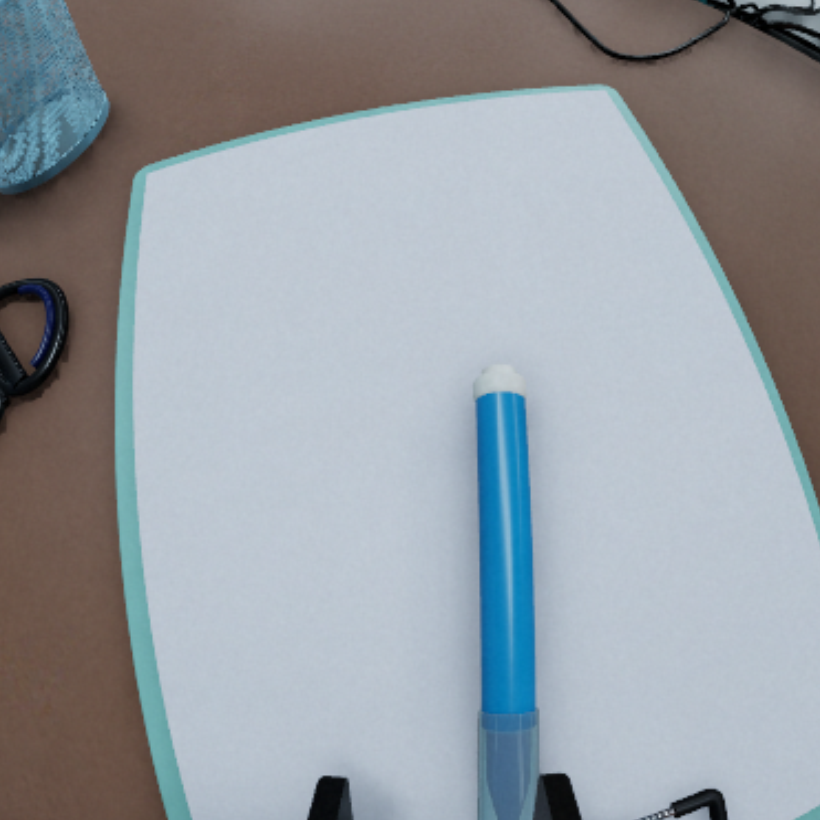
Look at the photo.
[INFO] EE-frame delta to the blue marker at (509, 403) (centimeters; positive means left and up and forward): [-1.8, +8.5, +5.5]
[INFO] fingertip distance (the light blue mesh cup at (62, 120)) (centimeters): 30.4
[INFO] the spot at (146, 310) forward separation from the fingertips along the gripper's pointing direction (centimeters): 8.9
[INFO] vertical gripper jog to the spot at (146, 310) in wrist frame (centimeters; positive means up): +11.5
